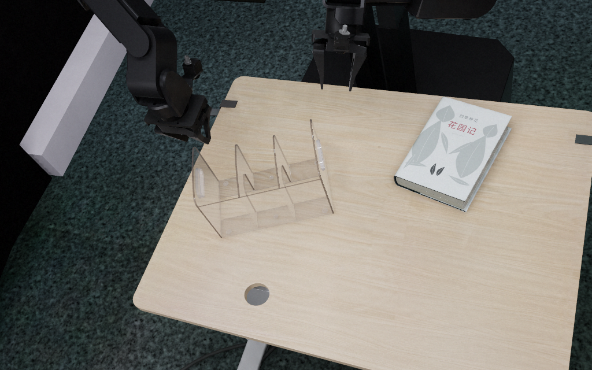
Say whether the white hardcover book at (472, 141) is located less than 5 ft from the camera that shot this. Yes or no? Answer: Yes
Camera-to-point (460, 21) range (feet)? Answer: 7.5
what is distance of point (88, 198) to the camera
Give it in feet. Answer: 7.4
For this image, determine the depth of point (244, 36). Give it in feet. Answer: 8.3
how far away is point (244, 36) from the white hardcover book at (472, 141)
Give it in feet. Answer: 5.0
